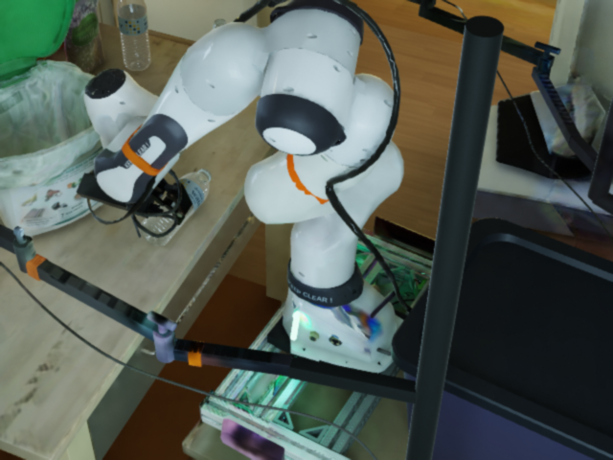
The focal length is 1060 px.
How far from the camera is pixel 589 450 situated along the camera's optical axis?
1.464m

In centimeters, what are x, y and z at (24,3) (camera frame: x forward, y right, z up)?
(182.3, -48.4, 38.8)

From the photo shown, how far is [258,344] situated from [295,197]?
1.277 feet

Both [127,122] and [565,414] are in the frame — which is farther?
[127,122]

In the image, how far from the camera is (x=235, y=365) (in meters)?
1.332

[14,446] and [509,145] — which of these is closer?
[14,446]

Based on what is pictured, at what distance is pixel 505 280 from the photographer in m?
1.694

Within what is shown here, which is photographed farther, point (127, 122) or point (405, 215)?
point (405, 215)

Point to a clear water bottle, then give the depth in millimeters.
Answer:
[128, 17], 2205 millimeters

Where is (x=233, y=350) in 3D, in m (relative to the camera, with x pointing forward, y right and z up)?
(1.330, -0.092, -0.150)

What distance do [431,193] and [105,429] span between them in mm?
1756

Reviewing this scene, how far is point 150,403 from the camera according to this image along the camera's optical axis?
245.0 centimetres

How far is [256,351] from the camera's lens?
1.330 m

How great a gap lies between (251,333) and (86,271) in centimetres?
78.9

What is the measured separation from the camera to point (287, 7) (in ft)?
4.461

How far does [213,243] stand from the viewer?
2063 millimetres

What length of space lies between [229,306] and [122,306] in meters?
1.325

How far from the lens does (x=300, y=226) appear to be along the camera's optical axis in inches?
68.15
